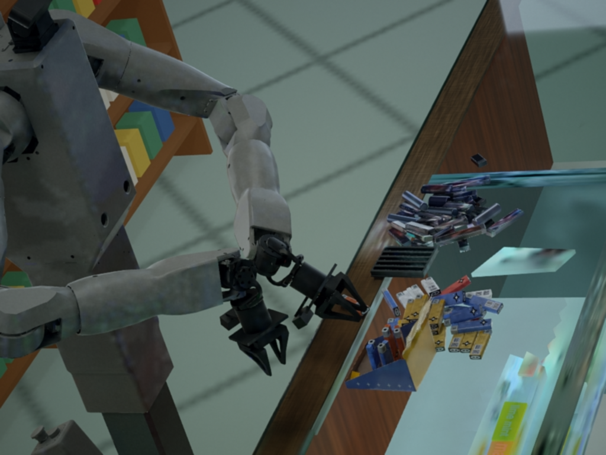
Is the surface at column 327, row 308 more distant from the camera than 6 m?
no
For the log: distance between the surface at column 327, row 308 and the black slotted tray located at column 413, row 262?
0.35 m
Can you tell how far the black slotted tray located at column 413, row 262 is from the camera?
3.97 m
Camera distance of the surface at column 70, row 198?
3.77 m
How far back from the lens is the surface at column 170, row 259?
3.48 m
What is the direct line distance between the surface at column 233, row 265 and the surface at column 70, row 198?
0.47 m
